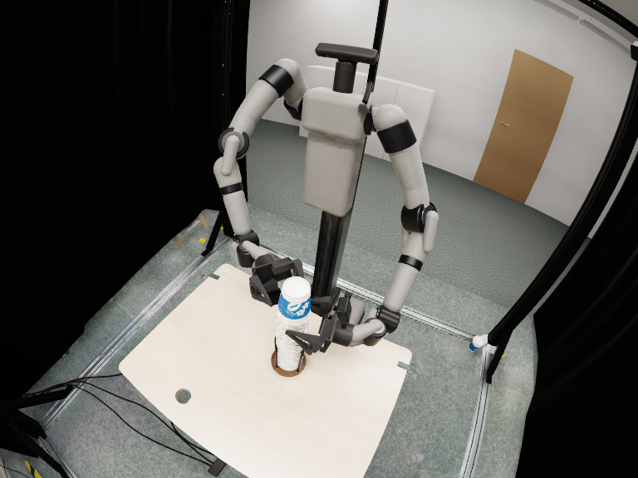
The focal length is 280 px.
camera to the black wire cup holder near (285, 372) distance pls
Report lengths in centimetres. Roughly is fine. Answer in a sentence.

That's 77 centimetres.

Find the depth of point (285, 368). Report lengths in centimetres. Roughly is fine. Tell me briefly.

Around 77 centimetres.

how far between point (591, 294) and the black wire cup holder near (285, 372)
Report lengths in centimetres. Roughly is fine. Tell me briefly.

approx 182 centimetres

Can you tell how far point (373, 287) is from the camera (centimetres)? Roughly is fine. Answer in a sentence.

That's 192 centimetres.

